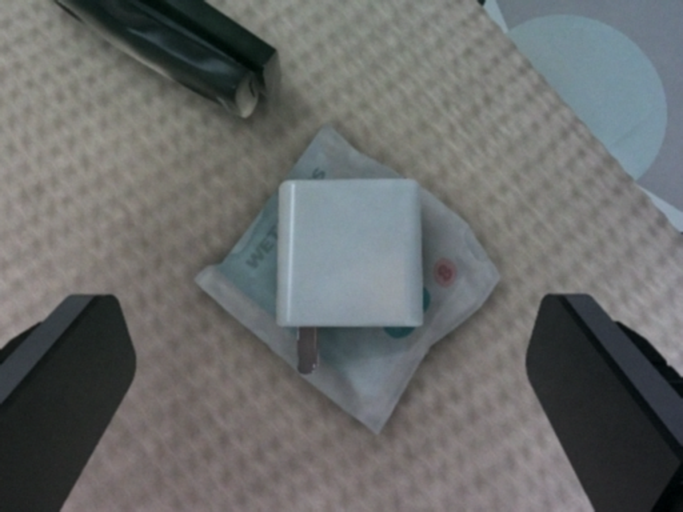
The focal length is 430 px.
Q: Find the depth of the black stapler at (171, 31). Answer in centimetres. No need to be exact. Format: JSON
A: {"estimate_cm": 16}
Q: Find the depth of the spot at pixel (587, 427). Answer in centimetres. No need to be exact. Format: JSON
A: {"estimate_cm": 7}
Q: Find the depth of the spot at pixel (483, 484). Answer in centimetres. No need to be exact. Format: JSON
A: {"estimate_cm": 18}
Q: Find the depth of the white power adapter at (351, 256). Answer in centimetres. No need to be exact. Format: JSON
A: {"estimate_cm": 15}
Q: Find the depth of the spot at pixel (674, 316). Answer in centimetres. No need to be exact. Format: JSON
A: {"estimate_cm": 19}
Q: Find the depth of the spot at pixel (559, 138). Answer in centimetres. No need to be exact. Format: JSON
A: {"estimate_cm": 20}
